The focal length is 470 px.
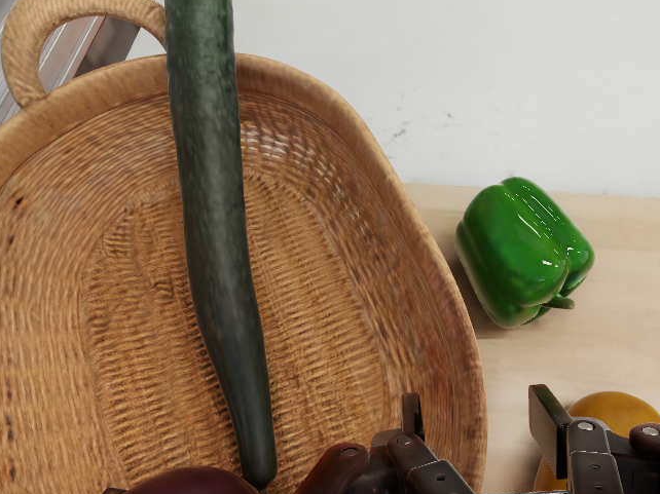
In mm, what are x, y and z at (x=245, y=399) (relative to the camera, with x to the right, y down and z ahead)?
(-46, 87, 270)

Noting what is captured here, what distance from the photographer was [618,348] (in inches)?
11.04

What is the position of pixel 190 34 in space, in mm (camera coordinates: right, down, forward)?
(-77, -121, 298)

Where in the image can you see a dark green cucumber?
(216,164)

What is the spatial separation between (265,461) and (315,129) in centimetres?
21.9

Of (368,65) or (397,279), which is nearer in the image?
(397,279)

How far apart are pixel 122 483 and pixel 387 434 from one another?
0.199 metres

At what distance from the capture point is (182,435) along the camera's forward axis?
11.73 inches

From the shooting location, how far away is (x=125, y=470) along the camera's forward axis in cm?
29.1

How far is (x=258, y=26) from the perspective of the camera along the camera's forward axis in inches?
19.54

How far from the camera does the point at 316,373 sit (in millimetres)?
295

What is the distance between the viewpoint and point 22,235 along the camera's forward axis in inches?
13.68

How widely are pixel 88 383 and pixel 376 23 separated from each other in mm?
398

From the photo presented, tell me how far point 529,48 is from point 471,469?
15.61 inches

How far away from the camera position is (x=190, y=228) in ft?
0.938

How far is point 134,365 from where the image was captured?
0.320 metres

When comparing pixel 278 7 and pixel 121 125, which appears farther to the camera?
pixel 278 7

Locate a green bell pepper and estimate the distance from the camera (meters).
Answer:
[536,268], 0.246 meters
